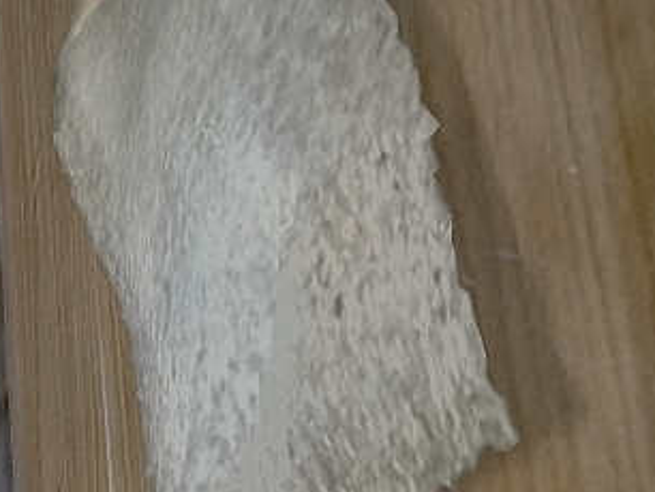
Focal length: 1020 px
Query: Which lies at a shorter distance from the camera: the whitish sheet at pixel 219,105 or the point at 544,202?
A. the point at 544,202
B. the whitish sheet at pixel 219,105
Result: A
Query: Judging from the image, how far is the whitish sheet at pixel 219,105 from the point at 561,424?
A. 0.145 m
B. 0.311 m
Result: A
Query: Is the point at 127,401 located more distant from the camera compared to the point at 561,424?
A. No
B. Yes
Result: B
Query: Given the point at 99,371 and the point at 457,80, return the one farther from the camera.
A. the point at 99,371
B. the point at 457,80
Result: A
Query: Say whether the point at 497,84 is located less than 0.2 m from the camera that shot this.
A. Yes
B. No
Result: B
Query: the depth at the point at 606,289?
A. 0.452 m
B. 0.230 m
Result: B
